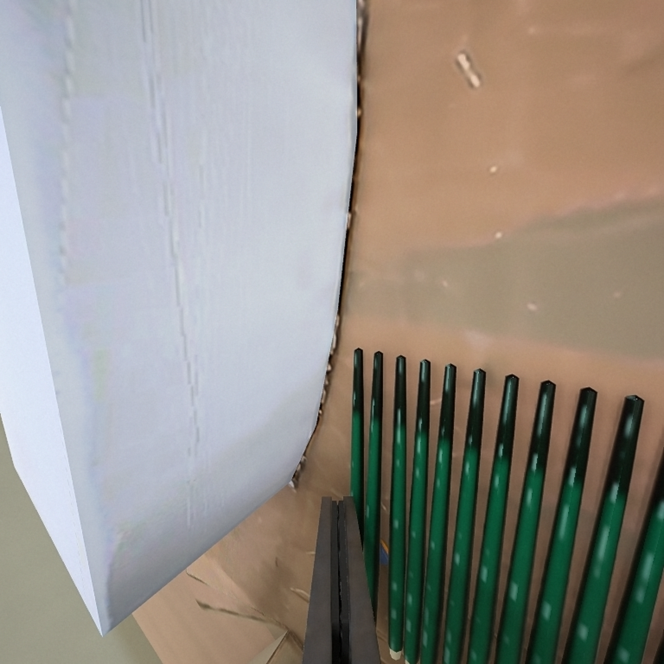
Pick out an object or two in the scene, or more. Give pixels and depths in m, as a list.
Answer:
- green handle [400,392]: 0.110 m

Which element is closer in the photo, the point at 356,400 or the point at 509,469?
the point at 509,469

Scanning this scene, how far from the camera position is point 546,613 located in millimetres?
93

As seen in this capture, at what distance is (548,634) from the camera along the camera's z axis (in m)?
0.093

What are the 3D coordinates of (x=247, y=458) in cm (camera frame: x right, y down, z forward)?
(-3.2, 4.8, 11.9)

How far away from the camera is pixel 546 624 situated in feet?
0.305

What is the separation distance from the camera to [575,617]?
9.0cm

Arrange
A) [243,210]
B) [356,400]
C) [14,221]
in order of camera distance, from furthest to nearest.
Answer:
[356,400] → [243,210] → [14,221]

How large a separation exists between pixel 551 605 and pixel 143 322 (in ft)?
0.458

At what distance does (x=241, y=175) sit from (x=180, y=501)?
0.103m

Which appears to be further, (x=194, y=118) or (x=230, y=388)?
(x=230, y=388)

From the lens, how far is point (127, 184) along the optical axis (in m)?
0.068

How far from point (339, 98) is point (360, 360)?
0.087 meters

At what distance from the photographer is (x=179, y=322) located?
3.29 inches

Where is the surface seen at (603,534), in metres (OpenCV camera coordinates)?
(0.071, 0.053, 0.081)

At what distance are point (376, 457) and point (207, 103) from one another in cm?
12.2

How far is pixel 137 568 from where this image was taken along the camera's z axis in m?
0.099

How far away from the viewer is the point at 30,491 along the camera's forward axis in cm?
13.2
